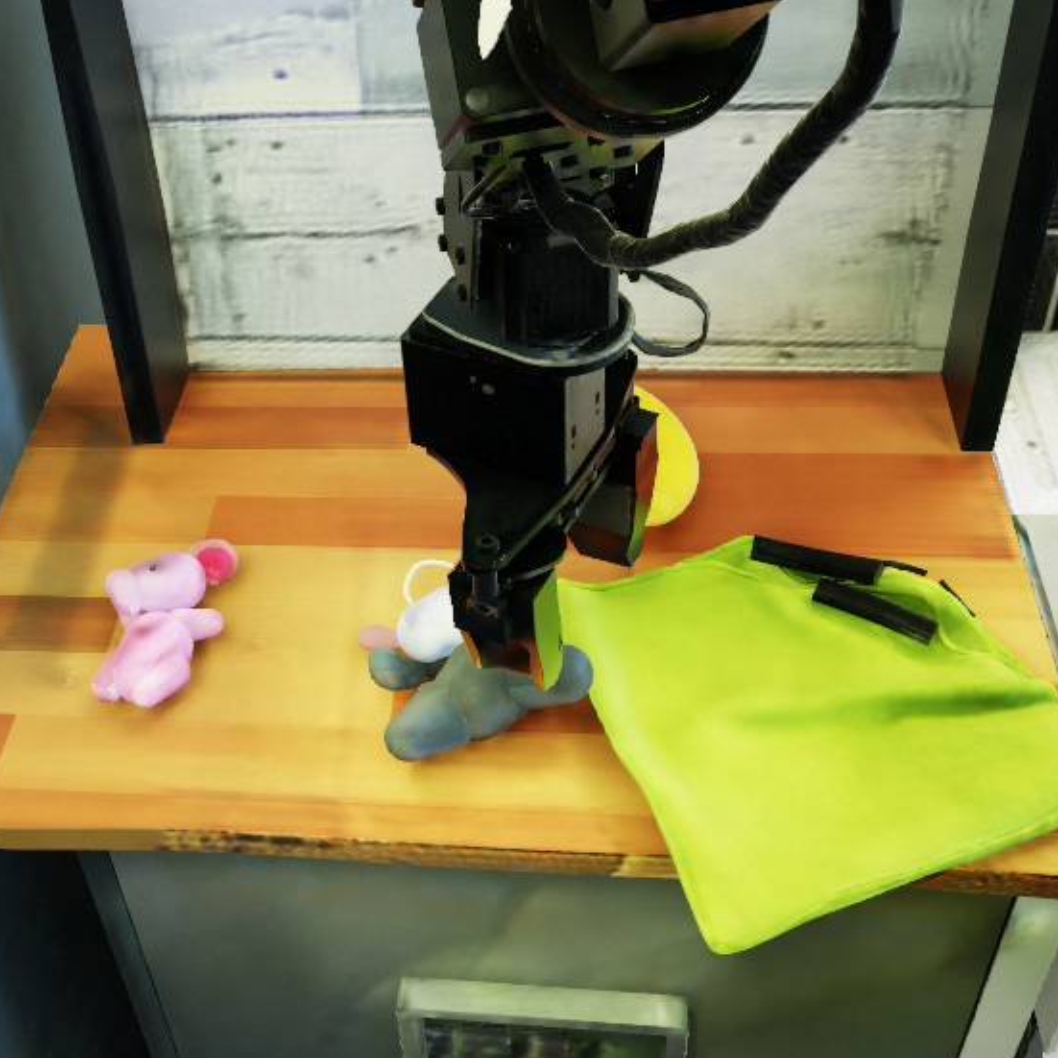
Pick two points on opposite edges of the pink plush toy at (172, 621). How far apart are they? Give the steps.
True size ≈ 4.0 cm
Edge pixels: (117, 613), (222, 629)
Apparent size = √((222 − 117)² + (629 − 613)²) = 106 px
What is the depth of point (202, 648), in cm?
53.5
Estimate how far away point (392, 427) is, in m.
0.621
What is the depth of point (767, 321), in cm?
61.0
